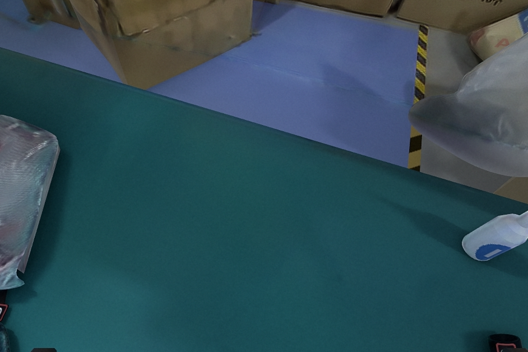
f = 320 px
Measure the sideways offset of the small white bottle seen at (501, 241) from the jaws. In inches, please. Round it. 9 in to the right.
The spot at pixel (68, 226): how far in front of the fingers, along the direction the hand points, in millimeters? 246 mm.
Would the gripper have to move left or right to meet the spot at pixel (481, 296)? Right.
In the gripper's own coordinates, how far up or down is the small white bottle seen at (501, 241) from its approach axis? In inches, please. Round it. 3 in down.
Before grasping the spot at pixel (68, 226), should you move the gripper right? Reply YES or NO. NO.
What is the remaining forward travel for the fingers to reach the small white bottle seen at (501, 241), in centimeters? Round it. 20 cm.
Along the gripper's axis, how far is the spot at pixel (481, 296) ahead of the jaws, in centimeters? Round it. 20 cm.
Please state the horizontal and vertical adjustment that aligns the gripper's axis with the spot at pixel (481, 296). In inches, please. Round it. 9 in to the right, 6 in down.
